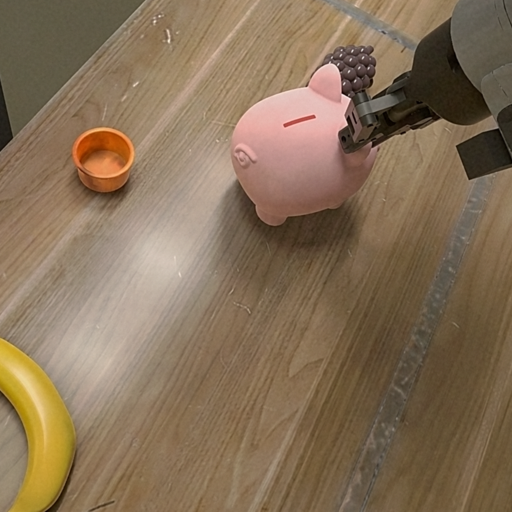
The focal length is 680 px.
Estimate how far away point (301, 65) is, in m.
0.827
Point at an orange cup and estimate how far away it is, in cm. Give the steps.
Location: (99, 168)
Edge pixels: (92, 189), (111, 128)
Span in the image = √((111 − 92)² + (189 − 128)²) = 64 px
Physical span ≈ 6.4 cm
Distance from the camera = focal length × physical span ÷ span in the image = 680 × 6.4 ÷ 64 = 68.0 cm
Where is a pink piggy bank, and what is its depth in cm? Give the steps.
Location: (292, 160)
Edge pixels: (272, 95), (335, 208)
Span in the image = √((335 − 272)² + (208 − 95)²) = 129 px
Physical span ≈ 12.5 cm
Distance from the camera = focal length × physical span ÷ span in the image = 680 × 12.5 ÷ 129 = 65.9 cm
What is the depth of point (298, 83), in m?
0.813
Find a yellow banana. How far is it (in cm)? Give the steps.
Location: (48, 452)
Edge pixels: (23, 352), (47, 509)
Span in the image = √((47 − 23)² + (509 − 352)²) = 159 px
Physical span ≈ 12.7 cm
Distance from the camera = focal length × physical span ÷ span in the image = 680 × 12.7 ÷ 159 = 54.3 cm
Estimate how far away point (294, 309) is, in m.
0.678
